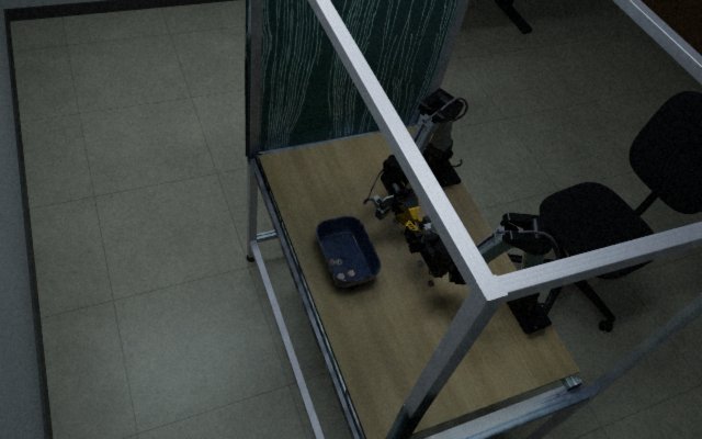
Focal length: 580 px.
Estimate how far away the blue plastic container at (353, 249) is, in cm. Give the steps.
Actual span ~ 24.0 cm
Edges: (335, 218), (362, 283)
Span in pixels = sqrt((362 - 335)**2 + (283 - 218)**2) = 70 px
Depth = focal length * actual span / span in pixels = 580 * 24.0 / 70 = 198.9 cm
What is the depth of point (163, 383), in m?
2.338
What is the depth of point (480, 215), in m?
2.116
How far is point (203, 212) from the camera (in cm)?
287.4
